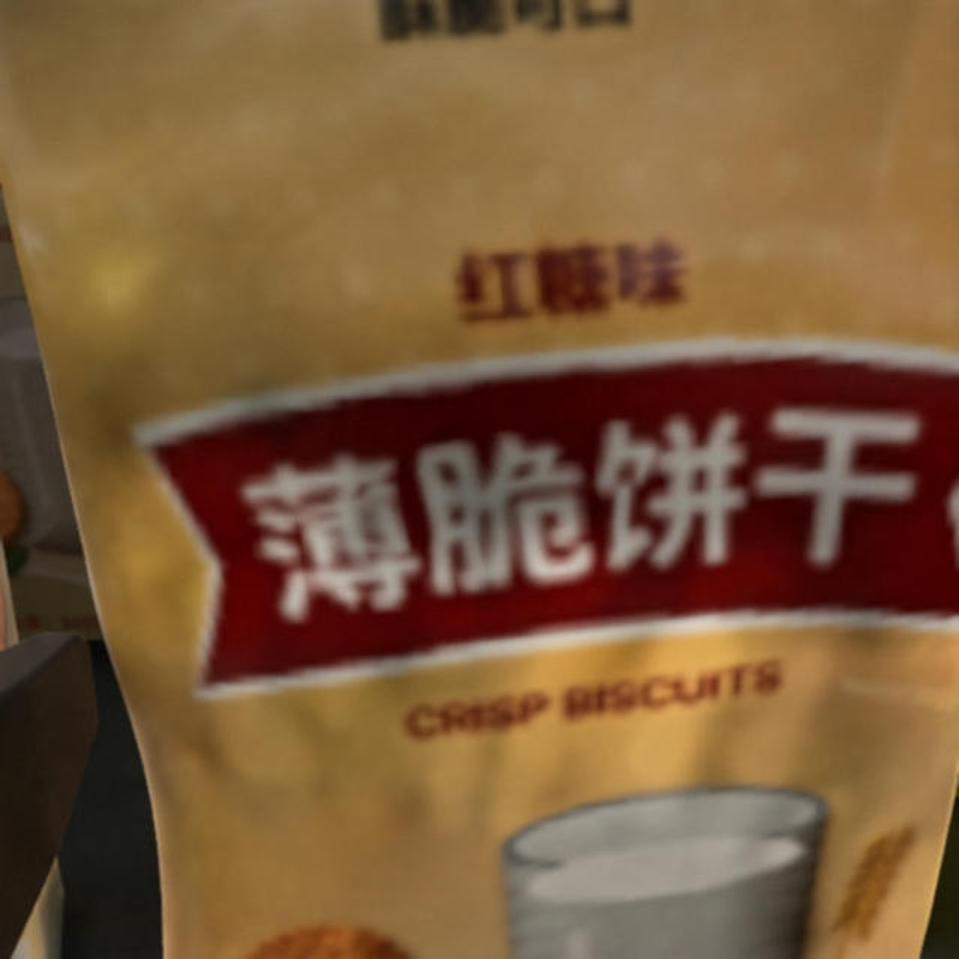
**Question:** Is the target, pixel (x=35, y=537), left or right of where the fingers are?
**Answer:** Left.

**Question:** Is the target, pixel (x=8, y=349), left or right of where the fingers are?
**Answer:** Left.

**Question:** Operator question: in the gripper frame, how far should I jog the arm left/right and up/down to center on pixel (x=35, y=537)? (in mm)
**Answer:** Go 95 millimeters left and 33 millimeters down.

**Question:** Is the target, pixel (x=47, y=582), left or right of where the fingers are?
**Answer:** Left.

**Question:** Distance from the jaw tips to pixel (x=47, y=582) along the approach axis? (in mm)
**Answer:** Close to 117 millimeters.

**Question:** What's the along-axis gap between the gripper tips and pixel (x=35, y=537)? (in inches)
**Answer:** Around 4.6 inches to go.

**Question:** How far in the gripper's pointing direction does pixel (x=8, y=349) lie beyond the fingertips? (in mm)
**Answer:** Around 115 millimeters to go.

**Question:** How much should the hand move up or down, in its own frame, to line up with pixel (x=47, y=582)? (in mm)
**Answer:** Move 43 millimeters down.

